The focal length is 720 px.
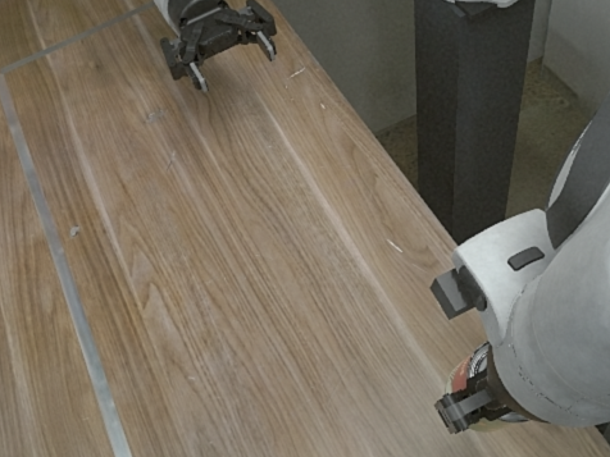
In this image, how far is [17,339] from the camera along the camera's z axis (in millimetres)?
919

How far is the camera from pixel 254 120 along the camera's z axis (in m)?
1.08

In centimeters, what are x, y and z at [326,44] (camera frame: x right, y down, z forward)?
(5.3, -47.1, 184.6)

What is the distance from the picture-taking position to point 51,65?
1.23m

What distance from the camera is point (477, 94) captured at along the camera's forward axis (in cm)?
130.8

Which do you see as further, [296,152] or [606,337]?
[296,152]

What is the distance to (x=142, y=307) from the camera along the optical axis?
0.92 metres

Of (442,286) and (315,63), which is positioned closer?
(442,286)

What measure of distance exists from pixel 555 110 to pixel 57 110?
149.9 cm

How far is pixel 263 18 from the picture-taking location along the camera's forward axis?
35.98 inches

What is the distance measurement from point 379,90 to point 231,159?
1105mm

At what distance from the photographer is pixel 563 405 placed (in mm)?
397

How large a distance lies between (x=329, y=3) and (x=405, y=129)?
0.55 metres

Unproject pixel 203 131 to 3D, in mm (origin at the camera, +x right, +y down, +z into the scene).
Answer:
(-154, -148, 1084)

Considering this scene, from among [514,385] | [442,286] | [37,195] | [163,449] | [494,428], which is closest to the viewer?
[514,385]

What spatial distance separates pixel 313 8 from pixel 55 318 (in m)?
1.10

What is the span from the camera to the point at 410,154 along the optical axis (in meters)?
2.12

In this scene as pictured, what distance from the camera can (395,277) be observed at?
35.27 inches

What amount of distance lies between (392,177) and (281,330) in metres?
0.27

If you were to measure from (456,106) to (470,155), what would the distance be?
16.2 cm

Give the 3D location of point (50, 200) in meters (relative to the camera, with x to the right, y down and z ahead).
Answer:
(-0.378, -0.042, 1.049)

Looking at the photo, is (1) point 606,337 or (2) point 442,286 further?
(2) point 442,286

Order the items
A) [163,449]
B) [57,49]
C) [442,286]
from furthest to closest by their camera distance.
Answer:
[57,49] > [163,449] > [442,286]
